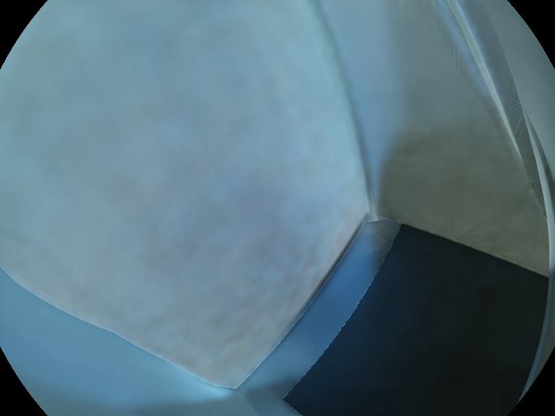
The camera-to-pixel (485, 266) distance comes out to 9cm.
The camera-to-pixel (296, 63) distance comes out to 8cm.
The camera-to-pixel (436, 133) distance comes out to 8cm.
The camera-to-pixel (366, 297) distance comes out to 12cm.
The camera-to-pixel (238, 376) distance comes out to 11cm.
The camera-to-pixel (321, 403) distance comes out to 8cm.
